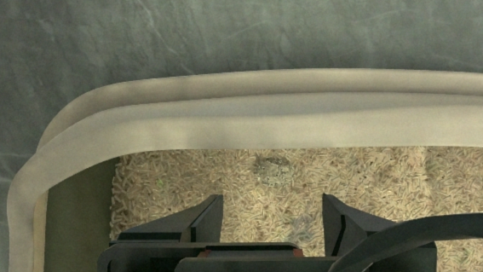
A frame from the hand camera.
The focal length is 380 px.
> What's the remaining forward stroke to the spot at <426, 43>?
85 mm.
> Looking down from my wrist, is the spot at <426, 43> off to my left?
Nope.
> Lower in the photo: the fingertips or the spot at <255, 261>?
The spot at <255, 261>.
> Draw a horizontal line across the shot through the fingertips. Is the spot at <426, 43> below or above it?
Above.
